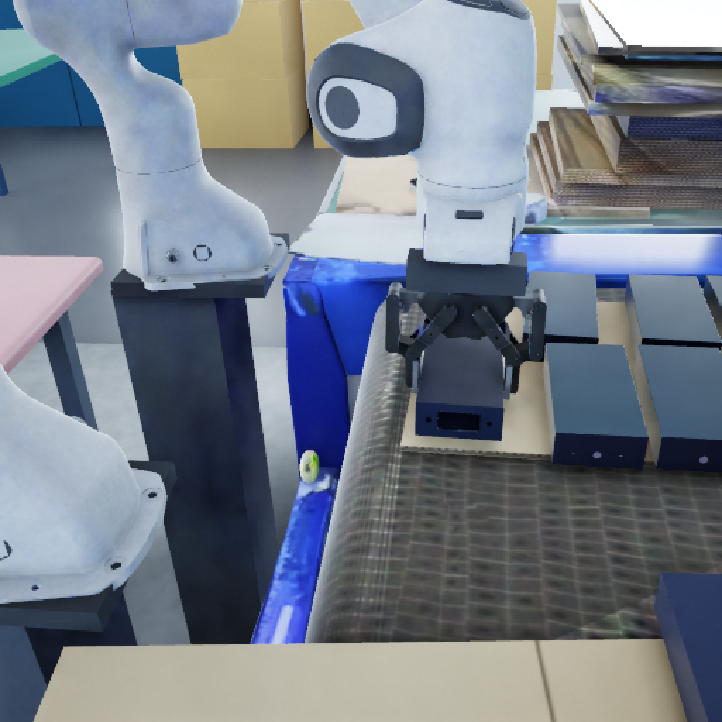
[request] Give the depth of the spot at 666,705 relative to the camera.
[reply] 48.9cm
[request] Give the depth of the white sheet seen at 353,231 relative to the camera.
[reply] 113.9cm
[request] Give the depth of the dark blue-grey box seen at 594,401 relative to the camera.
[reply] 71.2cm
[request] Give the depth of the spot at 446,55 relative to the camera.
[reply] 56.0cm
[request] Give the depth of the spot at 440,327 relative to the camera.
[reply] 69.3cm
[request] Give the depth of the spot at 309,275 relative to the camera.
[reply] 103.8cm
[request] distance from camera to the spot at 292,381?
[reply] 109.3cm
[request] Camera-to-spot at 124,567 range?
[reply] 59.1cm
